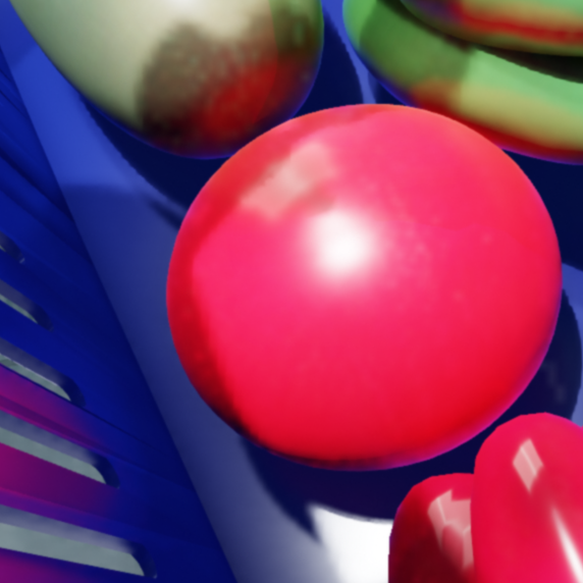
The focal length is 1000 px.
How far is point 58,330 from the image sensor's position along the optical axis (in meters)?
0.169

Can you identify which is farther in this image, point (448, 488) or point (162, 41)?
point (162, 41)

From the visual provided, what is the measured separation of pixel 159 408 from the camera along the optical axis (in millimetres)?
208

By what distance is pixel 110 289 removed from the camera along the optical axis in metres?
0.222

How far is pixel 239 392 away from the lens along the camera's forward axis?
0.526 ft

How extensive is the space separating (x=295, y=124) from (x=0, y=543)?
4.74 inches

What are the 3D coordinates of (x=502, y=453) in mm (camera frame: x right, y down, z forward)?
(27, 21, 133)

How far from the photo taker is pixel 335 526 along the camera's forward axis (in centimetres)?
19.1

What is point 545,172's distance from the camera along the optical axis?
209 millimetres

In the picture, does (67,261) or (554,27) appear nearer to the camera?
(554,27)

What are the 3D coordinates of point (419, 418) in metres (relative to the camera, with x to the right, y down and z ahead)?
(0.019, 0.019, 0.154)

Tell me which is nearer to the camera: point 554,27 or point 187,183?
point 554,27

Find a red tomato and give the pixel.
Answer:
(372,301)

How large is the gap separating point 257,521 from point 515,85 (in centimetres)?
9.4

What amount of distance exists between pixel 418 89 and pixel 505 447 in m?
0.073

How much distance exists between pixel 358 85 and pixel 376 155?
0.075 meters

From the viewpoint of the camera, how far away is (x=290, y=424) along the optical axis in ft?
0.518

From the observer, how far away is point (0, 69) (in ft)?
0.796
